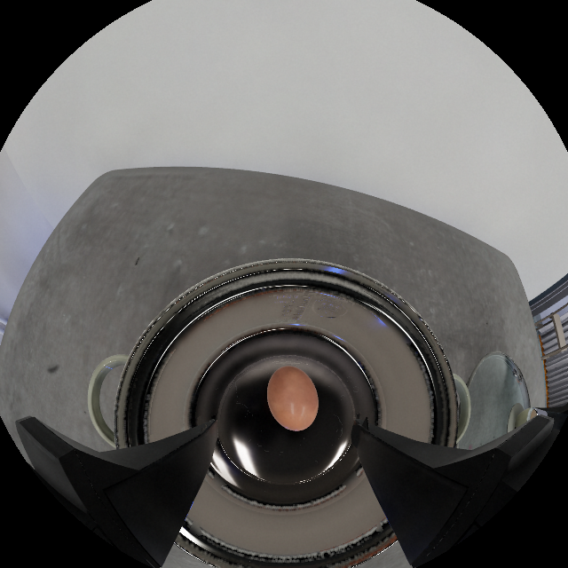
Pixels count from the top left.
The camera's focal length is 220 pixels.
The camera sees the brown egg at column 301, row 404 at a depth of 14.5 centimeters.
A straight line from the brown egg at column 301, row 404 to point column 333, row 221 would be 31.6 centimeters long.
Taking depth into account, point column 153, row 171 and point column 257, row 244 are 35.8 centimeters apart.
